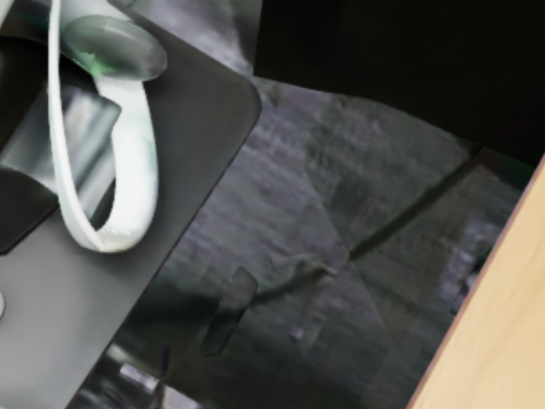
distance camera to the spot at pixel column 235, row 65 ... 145 cm.
the spot at pixel column 182, row 251 distance to camera ... 138 cm.
depth at the spot at pixel column 194, row 40 ... 146 cm.
